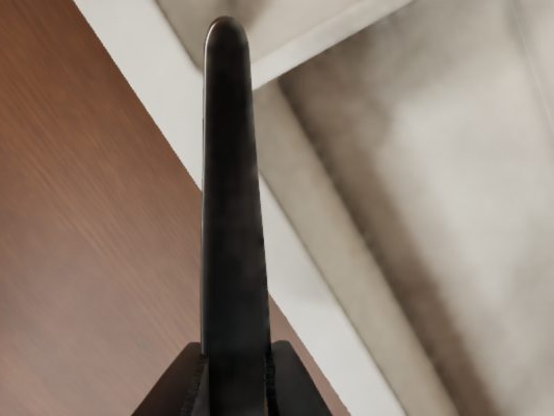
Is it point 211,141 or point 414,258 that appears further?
point 414,258

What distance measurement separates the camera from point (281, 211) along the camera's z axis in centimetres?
14.2

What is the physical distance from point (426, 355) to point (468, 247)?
0.170ft

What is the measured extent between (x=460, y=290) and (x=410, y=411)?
5.6 cm

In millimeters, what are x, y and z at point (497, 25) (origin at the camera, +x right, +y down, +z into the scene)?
(68, -56, 169)

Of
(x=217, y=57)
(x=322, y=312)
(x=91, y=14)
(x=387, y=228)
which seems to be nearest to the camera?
(x=217, y=57)

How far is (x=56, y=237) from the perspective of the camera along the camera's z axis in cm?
20.5

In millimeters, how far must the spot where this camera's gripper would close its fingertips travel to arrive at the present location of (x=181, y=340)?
136

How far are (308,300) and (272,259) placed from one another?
1.7 centimetres

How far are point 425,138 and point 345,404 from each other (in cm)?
9.1

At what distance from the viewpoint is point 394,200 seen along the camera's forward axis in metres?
0.196

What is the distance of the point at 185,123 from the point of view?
0.131 meters

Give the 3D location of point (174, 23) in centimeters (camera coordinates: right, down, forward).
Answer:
(-2.3, -4.2, 12.3)

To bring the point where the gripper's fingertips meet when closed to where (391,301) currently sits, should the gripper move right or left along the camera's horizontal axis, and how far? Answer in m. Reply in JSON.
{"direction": "right", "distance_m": 0.050}

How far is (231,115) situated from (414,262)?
0.490ft

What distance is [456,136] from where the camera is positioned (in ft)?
0.607

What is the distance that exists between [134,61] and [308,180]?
0.067 metres

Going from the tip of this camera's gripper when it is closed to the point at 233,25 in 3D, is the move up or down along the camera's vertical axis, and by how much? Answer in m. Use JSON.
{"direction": "up", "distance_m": 0.053}

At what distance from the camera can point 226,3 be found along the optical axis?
156mm

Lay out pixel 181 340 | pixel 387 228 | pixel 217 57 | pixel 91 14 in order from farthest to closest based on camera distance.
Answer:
1. pixel 181 340
2. pixel 387 228
3. pixel 91 14
4. pixel 217 57

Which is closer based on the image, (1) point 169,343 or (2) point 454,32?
(2) point 454,32

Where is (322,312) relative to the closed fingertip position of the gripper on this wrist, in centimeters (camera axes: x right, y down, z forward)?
(2.0, 0.1, 5.8)

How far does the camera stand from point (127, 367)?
0.234 metres

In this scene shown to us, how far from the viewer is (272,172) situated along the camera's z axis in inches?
5.71

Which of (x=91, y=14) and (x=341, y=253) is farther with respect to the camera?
(x=341, y=253)

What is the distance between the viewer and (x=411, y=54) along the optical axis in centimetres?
17.3

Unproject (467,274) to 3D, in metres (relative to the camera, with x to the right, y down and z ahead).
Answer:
(0.073, 0.025, 0.210)
